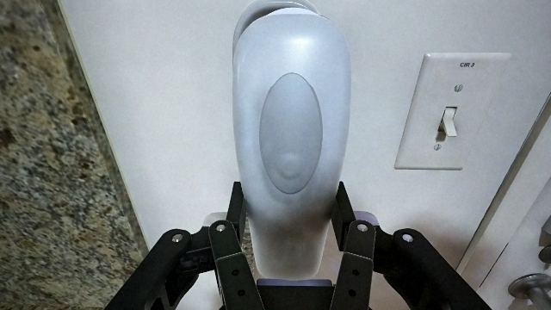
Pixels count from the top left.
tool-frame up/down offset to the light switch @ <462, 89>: up by 1.6 inches
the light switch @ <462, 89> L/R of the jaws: right
